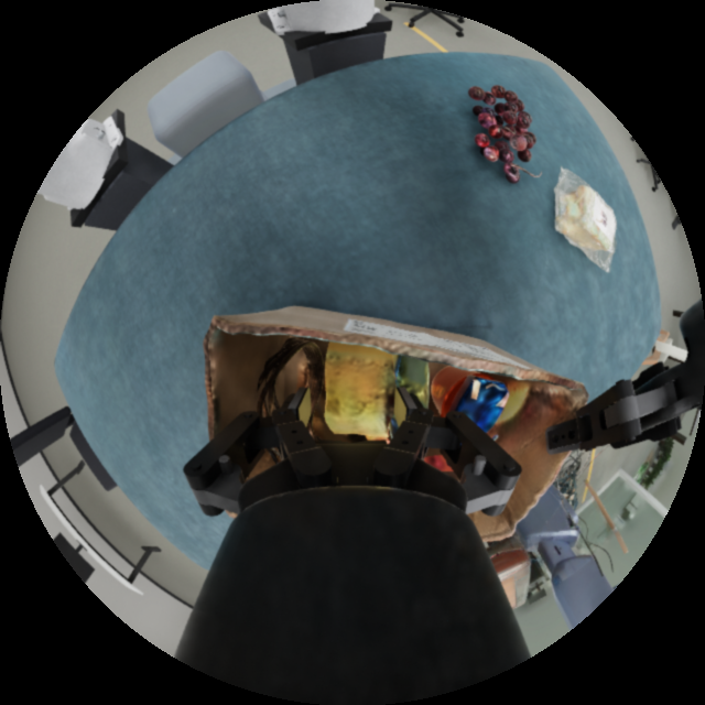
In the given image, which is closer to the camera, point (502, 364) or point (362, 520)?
point (362, 520)

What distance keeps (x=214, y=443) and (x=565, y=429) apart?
21.1cm

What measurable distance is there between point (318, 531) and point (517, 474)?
0.08m

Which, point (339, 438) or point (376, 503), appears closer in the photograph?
point (376, 503)

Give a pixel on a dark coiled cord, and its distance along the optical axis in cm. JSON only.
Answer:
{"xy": [297, 345], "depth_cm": 19.5}

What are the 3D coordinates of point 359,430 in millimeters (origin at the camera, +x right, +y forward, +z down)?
(6, 189, 62)

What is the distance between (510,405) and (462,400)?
63mm

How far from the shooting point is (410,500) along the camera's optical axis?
0.04 metres

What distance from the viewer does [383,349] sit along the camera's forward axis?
0.327ft

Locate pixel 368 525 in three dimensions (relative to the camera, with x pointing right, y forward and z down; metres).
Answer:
(0.003, 0.034, 0.030)

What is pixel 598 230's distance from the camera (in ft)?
0.56

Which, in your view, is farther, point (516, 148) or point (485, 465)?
point (516, 148)

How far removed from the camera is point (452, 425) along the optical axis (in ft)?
0.38

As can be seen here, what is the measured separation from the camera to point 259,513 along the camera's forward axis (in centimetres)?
4.1

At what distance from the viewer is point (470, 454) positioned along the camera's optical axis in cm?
9.5

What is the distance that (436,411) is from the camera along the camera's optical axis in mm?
273

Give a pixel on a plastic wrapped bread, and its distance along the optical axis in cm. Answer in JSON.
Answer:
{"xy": [574, 217], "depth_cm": 18.3}

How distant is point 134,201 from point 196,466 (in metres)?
0.54

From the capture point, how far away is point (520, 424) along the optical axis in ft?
0.57
